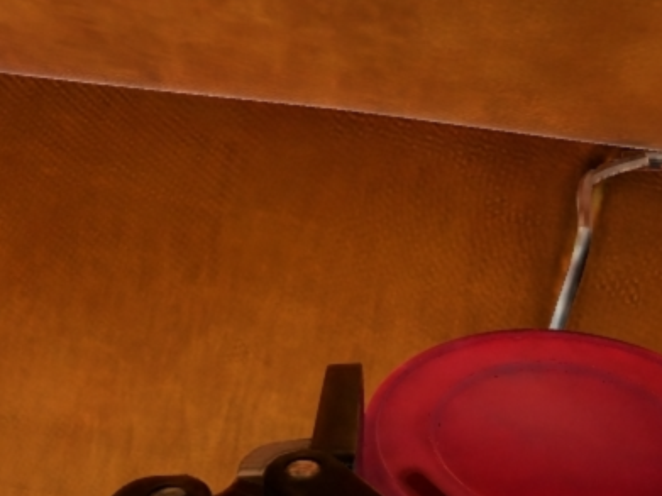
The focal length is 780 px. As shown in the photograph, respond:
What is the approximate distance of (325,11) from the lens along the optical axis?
0.218m

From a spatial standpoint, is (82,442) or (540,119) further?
(82,442)

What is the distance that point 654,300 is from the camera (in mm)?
279

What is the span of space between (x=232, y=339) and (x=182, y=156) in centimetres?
7.2

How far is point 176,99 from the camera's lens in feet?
0.998

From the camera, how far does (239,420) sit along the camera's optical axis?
296 mm

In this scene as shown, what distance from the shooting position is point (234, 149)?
0.977 feet

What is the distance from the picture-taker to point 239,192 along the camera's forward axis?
295 mm

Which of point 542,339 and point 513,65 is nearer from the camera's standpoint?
point 542,339

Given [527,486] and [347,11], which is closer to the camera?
[527,486]

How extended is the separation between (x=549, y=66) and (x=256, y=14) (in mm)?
87

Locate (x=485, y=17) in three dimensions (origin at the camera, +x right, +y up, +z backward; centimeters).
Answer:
(4.2, 6.3, -21.1)

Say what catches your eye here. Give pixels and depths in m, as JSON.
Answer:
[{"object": "thin bent rod", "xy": [617, 166], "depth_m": 0.270}]

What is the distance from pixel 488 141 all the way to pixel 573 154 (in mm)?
32

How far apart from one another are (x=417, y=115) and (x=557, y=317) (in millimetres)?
83

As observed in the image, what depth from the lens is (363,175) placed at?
29.1cm

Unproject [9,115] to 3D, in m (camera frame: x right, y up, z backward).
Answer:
(-0.123, 0.051, -0.309)

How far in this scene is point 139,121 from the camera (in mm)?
304
